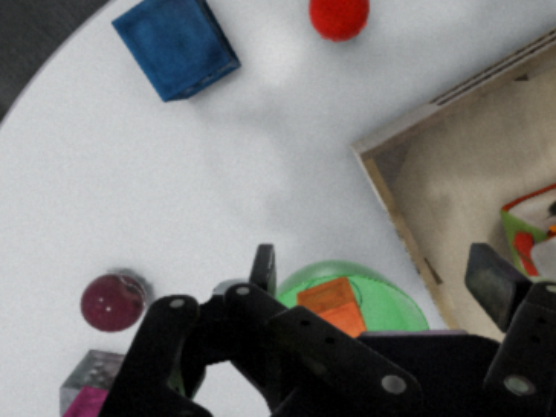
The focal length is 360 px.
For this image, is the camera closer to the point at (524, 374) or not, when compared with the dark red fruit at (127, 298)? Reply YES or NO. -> YES
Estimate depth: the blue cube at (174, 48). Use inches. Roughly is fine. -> 10 in
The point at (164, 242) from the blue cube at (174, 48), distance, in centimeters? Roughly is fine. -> 17 cm
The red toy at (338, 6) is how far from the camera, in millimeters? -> 243 mm
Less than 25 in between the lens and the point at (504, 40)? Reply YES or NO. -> YES
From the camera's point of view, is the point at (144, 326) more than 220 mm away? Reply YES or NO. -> NO
